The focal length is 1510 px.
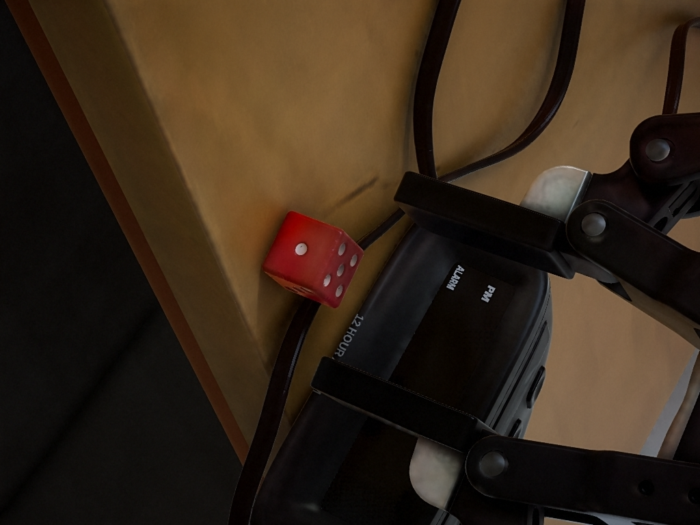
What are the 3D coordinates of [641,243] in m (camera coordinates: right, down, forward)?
(0.056, -0.004, 0.290)

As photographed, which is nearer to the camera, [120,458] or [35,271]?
[35,271]

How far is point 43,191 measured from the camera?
0.630 meters

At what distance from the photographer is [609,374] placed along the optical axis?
600mm

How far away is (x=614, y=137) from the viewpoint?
1.676ft

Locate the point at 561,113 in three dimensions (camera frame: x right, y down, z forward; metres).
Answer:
(0.065, -0.046, 0.461)

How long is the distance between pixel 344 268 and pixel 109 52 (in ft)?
0.281

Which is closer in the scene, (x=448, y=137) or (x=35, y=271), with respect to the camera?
(x=448, y=137)

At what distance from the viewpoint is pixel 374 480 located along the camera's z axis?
364 millimetres

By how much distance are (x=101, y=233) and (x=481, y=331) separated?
0.332 m

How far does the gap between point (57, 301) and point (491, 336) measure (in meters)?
0.331

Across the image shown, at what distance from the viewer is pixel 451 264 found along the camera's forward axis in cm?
38.5

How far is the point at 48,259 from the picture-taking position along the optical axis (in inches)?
25.51

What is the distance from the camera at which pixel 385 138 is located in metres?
0.366

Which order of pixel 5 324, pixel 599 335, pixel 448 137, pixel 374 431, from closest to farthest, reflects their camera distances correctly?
pixel 374 431
pixel 448 137
pixel 599 335
pixel 5 324

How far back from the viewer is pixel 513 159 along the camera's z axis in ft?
1.443

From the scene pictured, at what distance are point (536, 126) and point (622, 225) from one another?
13.9 cm

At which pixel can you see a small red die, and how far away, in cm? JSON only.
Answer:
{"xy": [314, 266], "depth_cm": 32.9}
